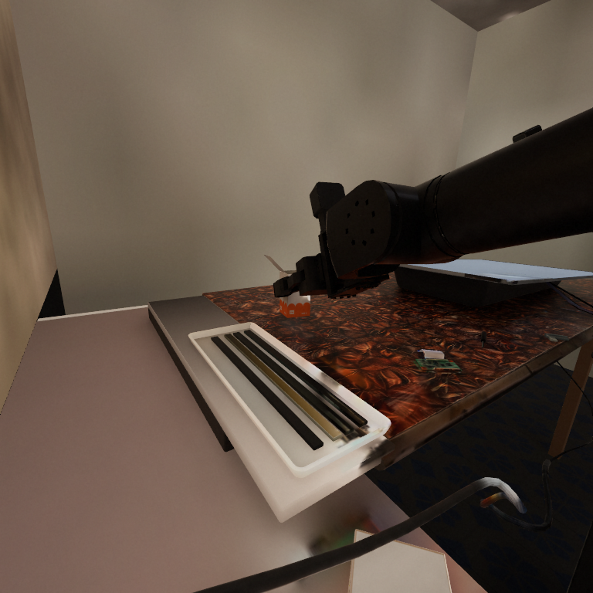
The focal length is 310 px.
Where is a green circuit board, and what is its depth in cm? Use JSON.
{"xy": [438, 366], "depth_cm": 46.6}
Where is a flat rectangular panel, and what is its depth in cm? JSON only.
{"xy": [414, 279], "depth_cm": 89.4}
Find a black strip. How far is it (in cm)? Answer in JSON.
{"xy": [286, 377], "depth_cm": 41.2}
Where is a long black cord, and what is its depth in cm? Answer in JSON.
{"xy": [328, 560], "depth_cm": 10.3}
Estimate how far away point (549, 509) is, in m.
0.294
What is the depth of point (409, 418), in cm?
35.1
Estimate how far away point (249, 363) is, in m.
0.457
